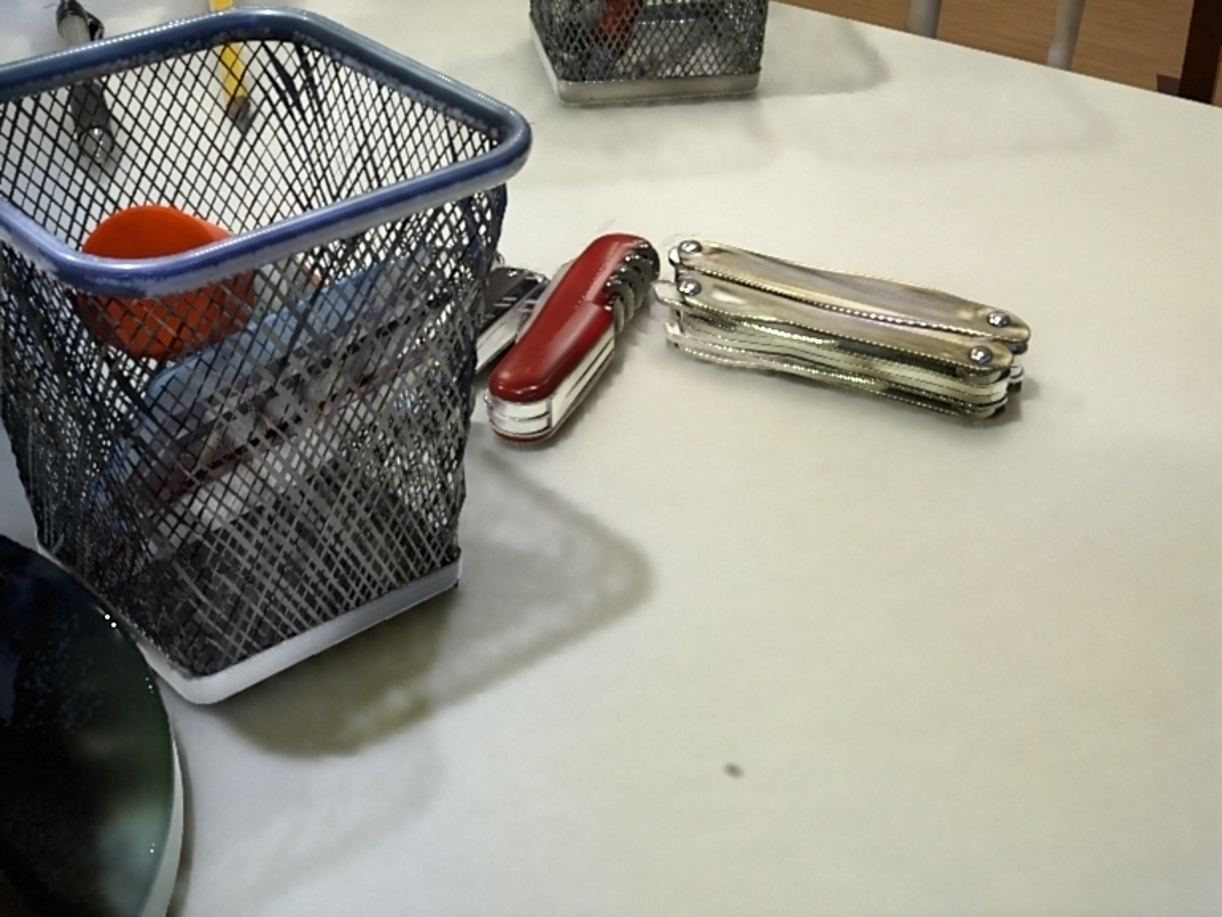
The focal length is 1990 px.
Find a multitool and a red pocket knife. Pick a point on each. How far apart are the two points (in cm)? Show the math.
Multitool: at (834, 312), depth ≈ 50.9 cm
Red pocket knife: at (548, 390), depth ≈ 47.8 cm
Difference across the image ≈ 7.5 cm
Depth difference = 50.9 − 47.8 = 3.1 cm
Distance = √(difference across the image² + depth difference²) = √(7.5² + 3.1²) = 8.1 cm
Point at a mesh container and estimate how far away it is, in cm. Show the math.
Location: (354, 546)
Opposite edges: (267, 6), (267, 676)
Apparent size = 676 − 6 = 670 px
Physical size ≈ 14.2 cm
Depth = focal length × physical size ÷ apparent size = 1990 × 14.2 ÷ 670 = 42.2 cm
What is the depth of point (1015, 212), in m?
0.599
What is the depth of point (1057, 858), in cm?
37.1
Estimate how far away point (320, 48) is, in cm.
41.8
